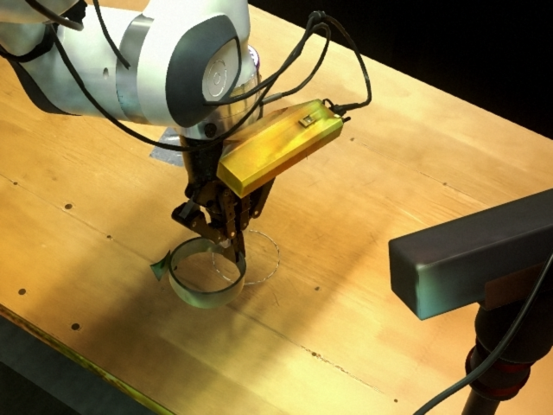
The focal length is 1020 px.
What's the as-the-crow-flies distance from point x=319, y=251 to the tape roll at x=198, y=245? (in cm) A rough figure will do. Return JSON.
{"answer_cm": 17}
How far off is the tape roll at x=198, y=245 from whoever took this picture? (in cm) A rough figure will do. Return JSON.
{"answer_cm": 110}
From the camera, how far is point x=263, y=357? (in cm) A rough figure will do. Return JSON.
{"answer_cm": 111}
distance camera point x=319, y=251
(in cm) A rough figure will do. Return JSON.
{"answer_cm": 120}
Not the pixel distance, the real one: how far is point x=168, y=324 from point x=263, y=357? (in cm) A rough figure will do. Return JSON.
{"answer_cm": 11}
how far away is point x=333, y=366 from the camera in this shot
(in cm) A rough figure will do. Return JSON.
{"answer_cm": 110}
